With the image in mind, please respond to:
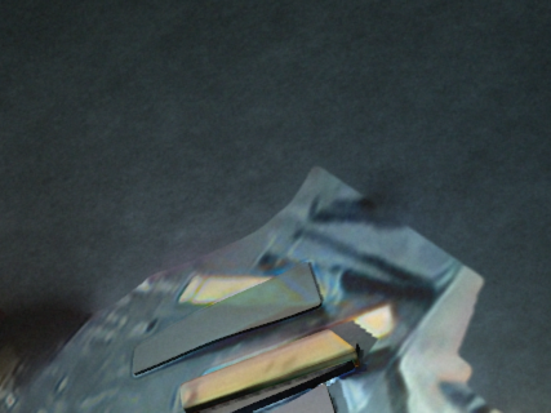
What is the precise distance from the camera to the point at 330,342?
0.732 metres

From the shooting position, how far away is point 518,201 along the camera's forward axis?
792mm

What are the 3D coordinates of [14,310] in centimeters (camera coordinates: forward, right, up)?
(88.1, -20.6, -8.2)

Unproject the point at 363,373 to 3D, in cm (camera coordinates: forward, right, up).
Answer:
(72.7, 5.7, -10.9)

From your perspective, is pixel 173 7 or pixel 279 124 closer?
pixel 279 124

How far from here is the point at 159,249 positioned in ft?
2.880

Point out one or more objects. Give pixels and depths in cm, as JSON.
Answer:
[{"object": "yellow-tan bar", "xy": [253, 380], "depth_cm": 73.0}, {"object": "flat grey strip", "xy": [192, 336], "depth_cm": 79.4}]

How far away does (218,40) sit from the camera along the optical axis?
3.497 ft

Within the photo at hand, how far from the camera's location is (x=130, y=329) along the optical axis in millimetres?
824

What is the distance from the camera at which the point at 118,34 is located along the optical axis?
1135 mm

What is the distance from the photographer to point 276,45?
3.374 ft

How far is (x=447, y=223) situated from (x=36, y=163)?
407mm

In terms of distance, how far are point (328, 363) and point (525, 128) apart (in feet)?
0.828

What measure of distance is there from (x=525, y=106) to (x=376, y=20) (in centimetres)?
20.0

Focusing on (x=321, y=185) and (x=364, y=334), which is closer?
(x=364, y=334)

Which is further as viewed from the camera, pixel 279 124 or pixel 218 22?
pixel 218 22

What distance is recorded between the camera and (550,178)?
798 mm

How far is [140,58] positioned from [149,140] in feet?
0.438
